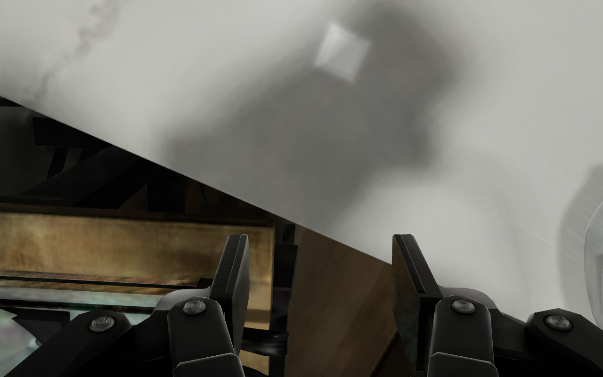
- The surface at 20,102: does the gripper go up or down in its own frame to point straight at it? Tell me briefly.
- The gripper should go up.
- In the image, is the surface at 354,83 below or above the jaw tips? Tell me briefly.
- The surface at 354,83 appears above the jaw tips in the image.
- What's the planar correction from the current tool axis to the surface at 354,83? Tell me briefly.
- Go 24 mm right and 34 mm up.
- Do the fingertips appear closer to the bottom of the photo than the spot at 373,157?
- Yes.
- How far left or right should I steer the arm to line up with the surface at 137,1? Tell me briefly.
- 95 mm left or so.
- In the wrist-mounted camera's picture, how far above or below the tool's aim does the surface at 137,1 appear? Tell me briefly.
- Estimate: 77 mm up.
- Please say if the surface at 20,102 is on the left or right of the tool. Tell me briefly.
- Easy: left.
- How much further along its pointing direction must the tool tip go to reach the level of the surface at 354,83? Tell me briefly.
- 143 mm ahead.
